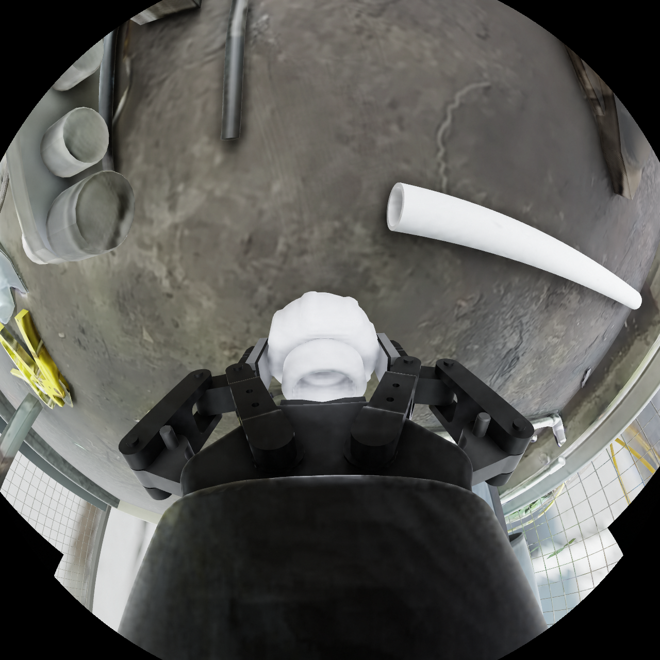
What distance is there between the white union fitting seen at x=306, y=336 and the white pipe seen at x=449, y=210? Roughly is fine. Tell me briefly.
It's about 11 centimeters.
Between the spot at pixel x=373, y=355 and the spot at pixel x=507, y=458, how far is it? Roughly is fine. Tell me briefly.
It's about 9 centimeters.
Is the spot at pixel x=501, y=226 or is the yellow pipe cutter seen at x=47, y=377 the farther one from the camera? Tell me briefly.
The yellow pipe cutter seen at x=47, y=377 is deeper.
Estimate the camera's range to the white union fitting seen at x=306, y=336. Roughly is fine. Tell me briefly.
Roughly 12 centimeters from the viewpoint.
Of the two, the white pipe seen at x=449, y=210 and the spot at pixel x=238, y=364, which is closest to the camera? Tell me briefly.
That would be the spot at pixel x=238, y=364.
Of the two, the spot at pixel x=55, y=378 and the spot at pixel x=348, y=303, which one is farther back? Tell me briefly.
It's the spot at pixel x=55, y=378.
Which is further into the scene, the spot at pixel x=459, y=427 or the spot at pixel x=507, y=458? Tell me briefly.
The spot at pixel x=459, y=427 is deeper.
Tell me how far into the scene the spot at pixel x=373, y=355 sits, measured from the camera. Roughly is fine. Tell me briefly.
It's 14 centimeters away.
